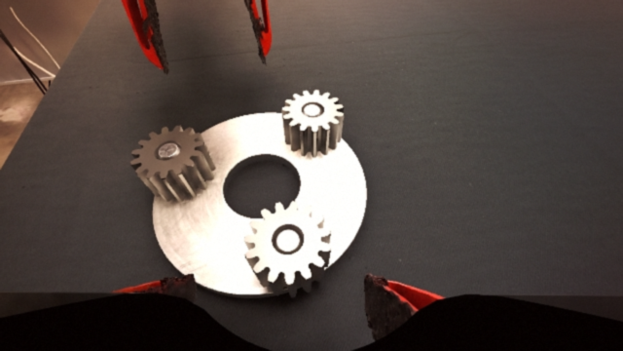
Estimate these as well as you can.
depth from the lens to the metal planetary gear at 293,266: 12 cm
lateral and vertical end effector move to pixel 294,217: 0 cm right; 3 cm up
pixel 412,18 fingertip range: 36 cm
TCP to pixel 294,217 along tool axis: 5 cm
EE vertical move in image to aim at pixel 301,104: Up
